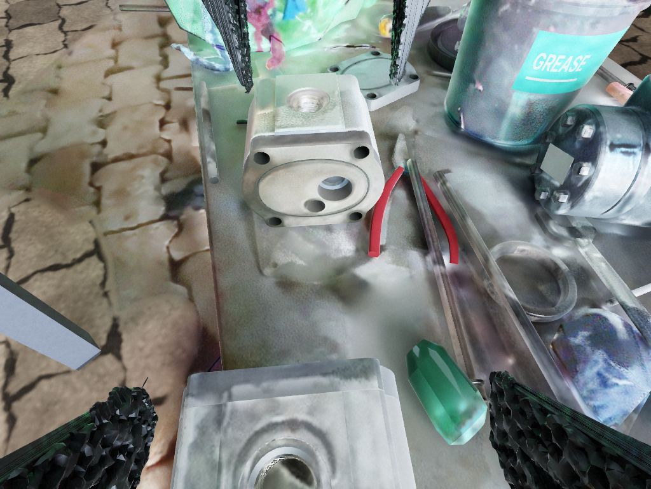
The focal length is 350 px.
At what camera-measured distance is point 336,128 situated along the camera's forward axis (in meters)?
0.22

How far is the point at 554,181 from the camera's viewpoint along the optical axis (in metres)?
0.28

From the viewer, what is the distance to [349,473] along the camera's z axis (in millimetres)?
115

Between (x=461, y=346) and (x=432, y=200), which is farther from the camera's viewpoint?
(x=432, y=200)

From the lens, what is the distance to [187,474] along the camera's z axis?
11.7 cm

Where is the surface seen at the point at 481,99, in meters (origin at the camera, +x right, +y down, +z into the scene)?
(0.142, -0.132, 0.317)

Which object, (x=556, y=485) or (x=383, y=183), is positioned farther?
(x=383, y=183)

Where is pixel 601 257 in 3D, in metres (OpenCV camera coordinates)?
(0.198, 0.009, 0.250)

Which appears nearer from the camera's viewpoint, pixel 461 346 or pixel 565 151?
pixel 461 346

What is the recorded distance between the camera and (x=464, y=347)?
215mm

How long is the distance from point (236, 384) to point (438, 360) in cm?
11.6

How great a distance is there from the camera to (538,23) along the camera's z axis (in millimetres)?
253

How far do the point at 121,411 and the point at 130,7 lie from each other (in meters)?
0.59

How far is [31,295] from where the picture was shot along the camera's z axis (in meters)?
0.45

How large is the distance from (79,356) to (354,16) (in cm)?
64.5

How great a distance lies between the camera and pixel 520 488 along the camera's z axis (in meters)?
0.08
